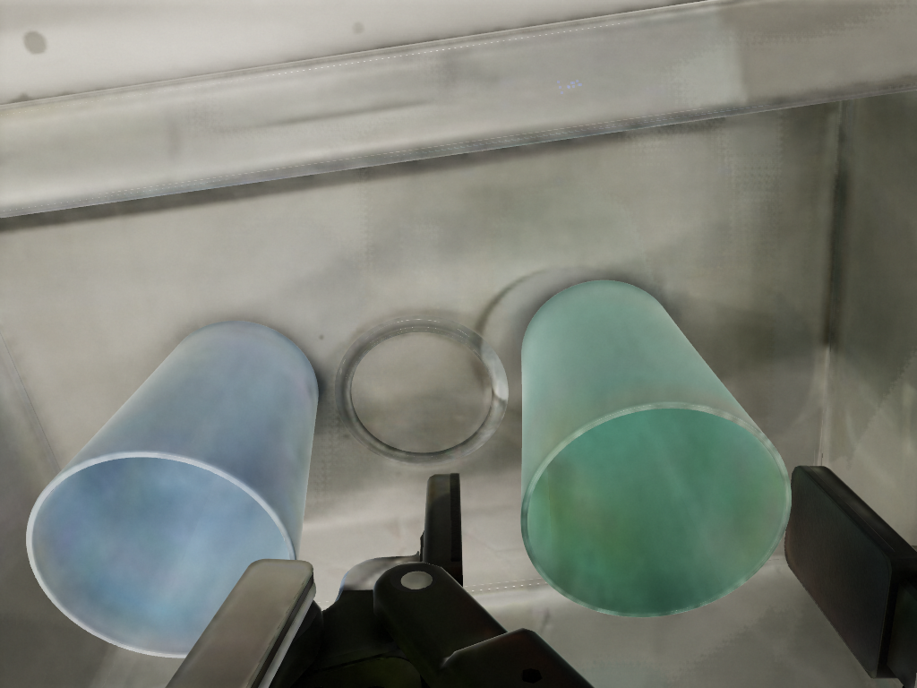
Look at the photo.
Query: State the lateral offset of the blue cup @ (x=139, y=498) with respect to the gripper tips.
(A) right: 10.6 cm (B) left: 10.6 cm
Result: (B)
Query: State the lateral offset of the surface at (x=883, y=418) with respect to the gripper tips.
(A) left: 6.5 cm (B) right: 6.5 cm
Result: (B)
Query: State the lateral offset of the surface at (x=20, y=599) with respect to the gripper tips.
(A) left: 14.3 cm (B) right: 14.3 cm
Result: (A)
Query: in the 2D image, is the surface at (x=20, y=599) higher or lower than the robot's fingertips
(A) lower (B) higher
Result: (A)
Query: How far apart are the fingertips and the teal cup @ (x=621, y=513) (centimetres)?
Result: 1.1 cm
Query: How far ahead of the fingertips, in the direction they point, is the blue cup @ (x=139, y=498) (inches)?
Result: 0.6 in
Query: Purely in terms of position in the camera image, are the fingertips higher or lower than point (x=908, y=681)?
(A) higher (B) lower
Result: (A)
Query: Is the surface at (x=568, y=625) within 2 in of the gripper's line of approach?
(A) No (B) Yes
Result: (A)
